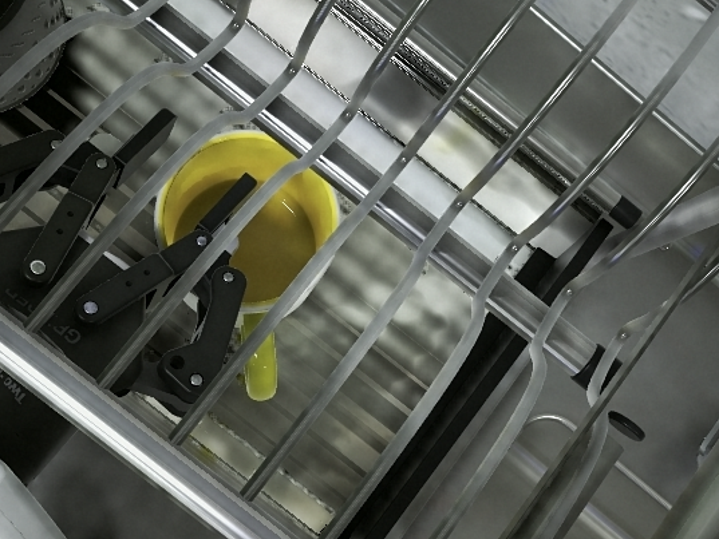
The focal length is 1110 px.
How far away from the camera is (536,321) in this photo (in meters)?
0.401

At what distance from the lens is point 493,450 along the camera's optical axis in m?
0.327

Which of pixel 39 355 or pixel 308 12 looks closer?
pixel 39 355

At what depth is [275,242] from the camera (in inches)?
23.28

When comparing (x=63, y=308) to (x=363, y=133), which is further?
(x=363, y=133)

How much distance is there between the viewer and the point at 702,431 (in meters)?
0.666

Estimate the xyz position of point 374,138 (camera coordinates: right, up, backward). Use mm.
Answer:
(8, 73, -613)

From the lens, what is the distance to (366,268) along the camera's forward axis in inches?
23.75

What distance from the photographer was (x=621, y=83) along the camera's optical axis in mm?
583

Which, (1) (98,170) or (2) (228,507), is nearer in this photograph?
(2) (228,507)

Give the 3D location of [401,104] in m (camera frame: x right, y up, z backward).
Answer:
(0.022, 0.089, -0.599)

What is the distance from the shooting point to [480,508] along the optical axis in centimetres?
80.4

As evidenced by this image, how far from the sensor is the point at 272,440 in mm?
585

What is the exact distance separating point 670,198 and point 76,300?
0.725 feet

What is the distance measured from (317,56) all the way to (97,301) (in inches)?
9.24

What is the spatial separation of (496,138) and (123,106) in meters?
0.200
